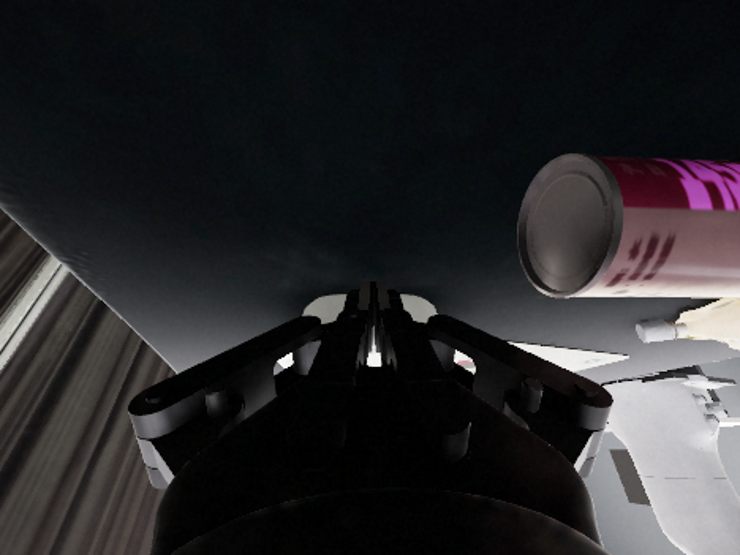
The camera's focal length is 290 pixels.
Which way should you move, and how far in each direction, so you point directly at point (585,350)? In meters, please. Right by 0.250 m, down by 0.131 m
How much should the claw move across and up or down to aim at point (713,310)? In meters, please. Right by 0.276 m, down by 0.039 m
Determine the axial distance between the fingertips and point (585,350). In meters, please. About 0.141 m
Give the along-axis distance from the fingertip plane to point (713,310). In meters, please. About 0.059 m
